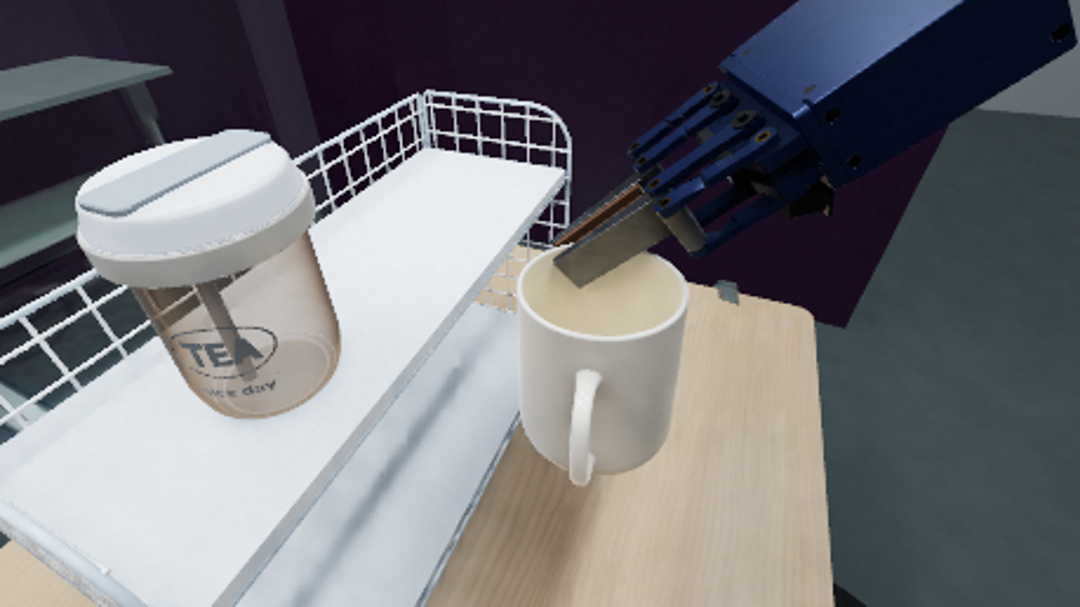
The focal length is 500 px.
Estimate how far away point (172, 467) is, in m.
0.218
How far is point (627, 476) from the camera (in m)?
0.429
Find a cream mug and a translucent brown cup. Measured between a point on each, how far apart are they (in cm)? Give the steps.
Cream mug: at (622, 349), depth ≈ 20.2 cm
Translucent brown cup: at (269, 278), depth ≈ 19.5 cm
Difference across the image ≈ 14.2 cm
Depth difference = 20.2 − 19.5 = 0.7 cm
Total distance = √(difference across the image² + depth difference²) = √(14.2² + 0.7²) = 14.2 cm
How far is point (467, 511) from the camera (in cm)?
40.0
